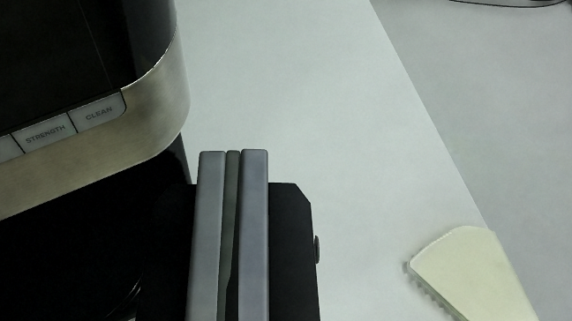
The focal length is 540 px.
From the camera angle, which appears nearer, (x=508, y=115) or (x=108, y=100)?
(x=108, y=100)

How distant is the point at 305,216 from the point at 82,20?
0.081 m

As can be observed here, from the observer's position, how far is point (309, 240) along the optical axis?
81 mm

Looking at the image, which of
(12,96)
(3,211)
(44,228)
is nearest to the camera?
(12,96)

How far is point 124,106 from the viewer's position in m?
0.160

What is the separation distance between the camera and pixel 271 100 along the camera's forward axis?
0.485 m

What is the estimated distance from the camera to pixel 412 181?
0.452 metres

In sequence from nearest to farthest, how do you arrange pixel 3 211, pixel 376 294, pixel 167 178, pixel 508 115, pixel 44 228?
1. pixel 3 211
2. pixel 167 178
3. pixel 44 228
4. pixel 376 294
5. pixel 508 115

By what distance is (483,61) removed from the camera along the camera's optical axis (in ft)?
2.240

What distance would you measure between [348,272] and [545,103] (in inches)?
15.25

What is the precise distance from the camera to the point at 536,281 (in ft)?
1.816

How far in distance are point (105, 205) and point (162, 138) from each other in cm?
21.2

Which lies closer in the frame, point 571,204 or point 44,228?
point 44,228

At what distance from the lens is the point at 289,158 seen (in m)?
0.457

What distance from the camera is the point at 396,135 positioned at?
1.551ft

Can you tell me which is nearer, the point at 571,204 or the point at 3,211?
the point at 3,211

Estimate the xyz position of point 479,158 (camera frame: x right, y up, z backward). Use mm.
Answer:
(216, 3, -617)

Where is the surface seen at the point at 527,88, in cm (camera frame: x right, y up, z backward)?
(29.0, 8.7, -66.5)

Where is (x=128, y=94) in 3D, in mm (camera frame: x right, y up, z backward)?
(-48, 20, -159)

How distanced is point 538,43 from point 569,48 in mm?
38

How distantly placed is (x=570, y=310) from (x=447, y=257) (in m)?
0.212

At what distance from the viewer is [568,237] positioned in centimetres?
57.7

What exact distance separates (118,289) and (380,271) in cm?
19.2
